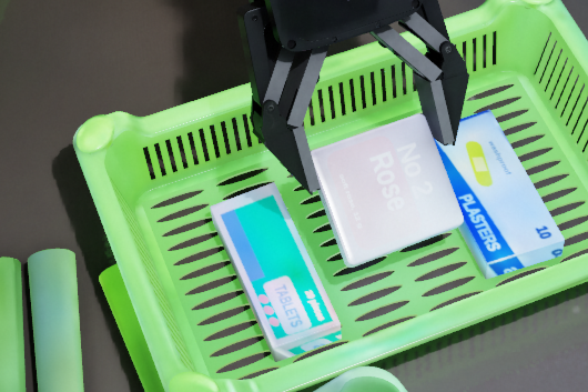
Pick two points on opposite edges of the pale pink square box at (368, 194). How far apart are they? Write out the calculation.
Real span ~ 7.2 cm
Edge pixels: (325, 211), (444, 166)
Span in pixels = sqrt((444 - 325)**2 + (211 - 166)**2) = 127 px
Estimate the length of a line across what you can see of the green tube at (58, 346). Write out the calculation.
Real span ~ 2.5 cm
Edge pixels: (34, 348), (80, 345)
Span in pixels = sqrt((80 - 34)**2 + (348 - 345)**2) = 46 px
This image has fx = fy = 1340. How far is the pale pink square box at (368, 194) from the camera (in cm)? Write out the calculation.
Depth = focal length * real span / span in pixels = 1340 * 7.2 / 127 = 76.0 cm
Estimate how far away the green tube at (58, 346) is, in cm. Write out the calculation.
Depth = focal length * real span / span in pixels = 1340 * 2.5 / 46 = 72.8 cm
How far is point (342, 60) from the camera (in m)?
0.801
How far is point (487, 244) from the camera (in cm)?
75.8
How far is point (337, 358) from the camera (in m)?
0.695
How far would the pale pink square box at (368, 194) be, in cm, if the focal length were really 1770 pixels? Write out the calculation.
Depth = focal length * real span / span in pixels = 1770 * 7.2 / 127 = 100.3 cm
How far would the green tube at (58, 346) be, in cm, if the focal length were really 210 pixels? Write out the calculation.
Depth = focal length * real span / span in pixels = 210 * 2.5 / 46 = 11.4 cm
